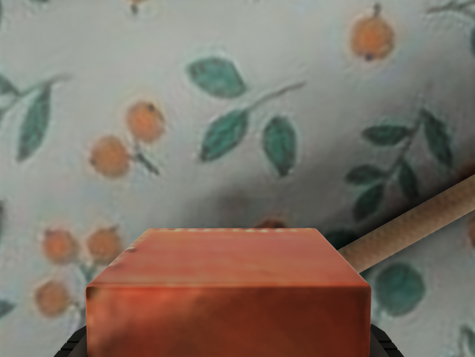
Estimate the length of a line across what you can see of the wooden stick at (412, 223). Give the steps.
Physical span ≈ 1.6 cm
Endpoints: (406, 212), (420, 238)
Span in pixels = √((420 - 406)² + (238 - 212)²) = 30 px
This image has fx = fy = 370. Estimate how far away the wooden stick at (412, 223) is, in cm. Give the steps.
Distance from the camera = focal length × physical span / span in pixels = 370 × 1.6 / 30 = 19.7 cm
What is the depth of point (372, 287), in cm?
22.1
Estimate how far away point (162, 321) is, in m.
0.094
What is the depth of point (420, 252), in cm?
22.0
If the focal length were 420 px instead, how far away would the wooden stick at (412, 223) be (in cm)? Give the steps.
Distance from the camera = focal length × physical span / span in pixels = 420 × 1.6 / 30 = 22.4 cm
